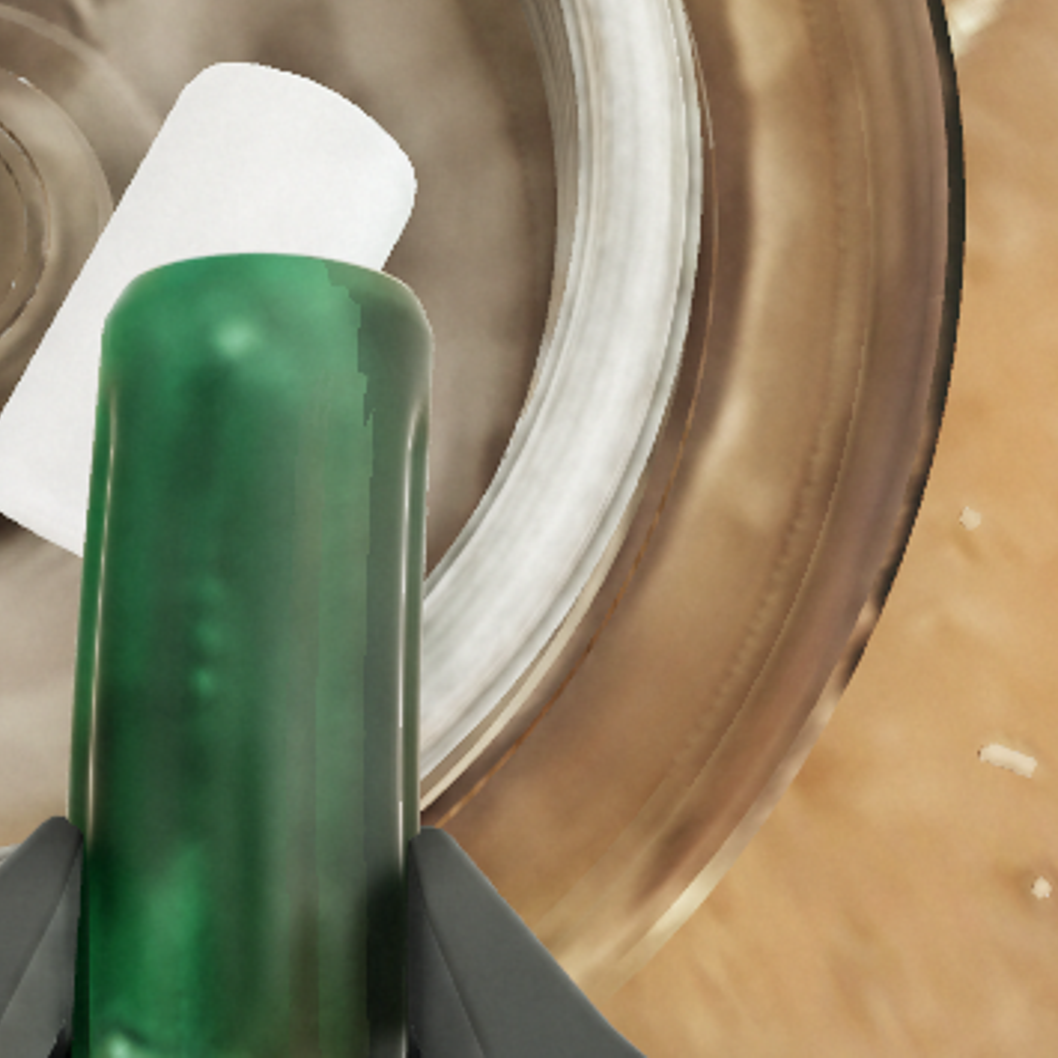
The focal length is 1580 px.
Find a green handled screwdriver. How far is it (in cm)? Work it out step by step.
Position in the image: (225, 439)
Edge pixels: (75, 651), (419, 661)
Apparent size = √((419 - 75)² + (661 - 651)²) = 344 px
Real size ≈ 2.4 cm
Depth = focal length × real size / apparent size = 1580 × 2.4 / 344 = 11.0 cm
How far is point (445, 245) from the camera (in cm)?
18.2
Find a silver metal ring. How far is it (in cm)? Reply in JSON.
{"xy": [499, 561], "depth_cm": 14.3}
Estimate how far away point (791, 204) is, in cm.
16.2
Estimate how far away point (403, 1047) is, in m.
0.102
